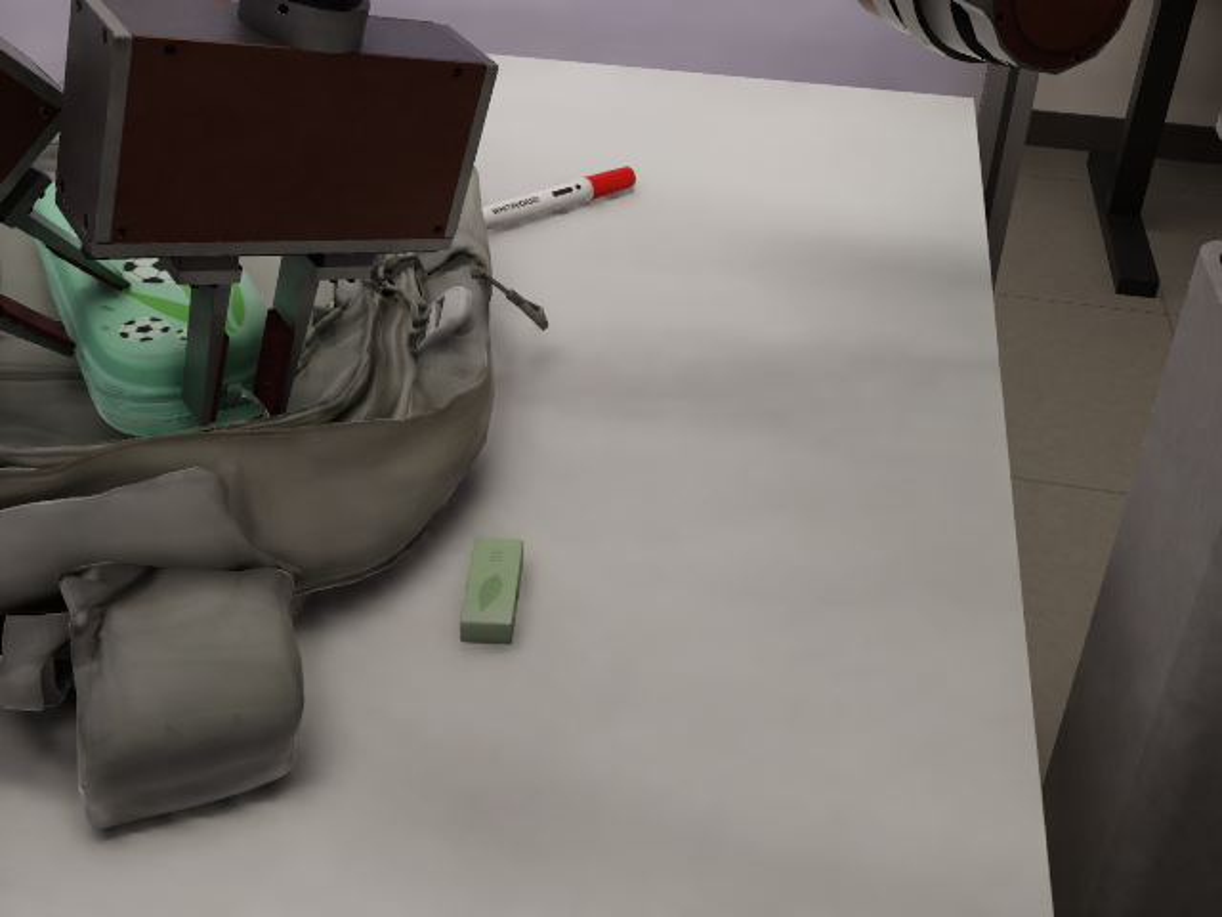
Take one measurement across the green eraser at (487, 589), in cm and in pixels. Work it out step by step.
Physical span ≈ 2.2 cm
Endpoints: (465, 587), (519, 594)
Apparent span = √((519 − 465)² + (594 − 587)²) = 54 px
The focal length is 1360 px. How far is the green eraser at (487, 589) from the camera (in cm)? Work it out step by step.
Depth = focal length × physical span / apparent span = 1360 × 2.2 / 54 = 55.4 cm
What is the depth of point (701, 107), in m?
1.058
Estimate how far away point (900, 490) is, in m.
0.633
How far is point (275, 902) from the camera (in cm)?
43.2
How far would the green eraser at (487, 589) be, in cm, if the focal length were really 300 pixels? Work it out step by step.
Depth = focal length × physical span / apparent span = 300 × 2.2 / 54 = 12.2 cm
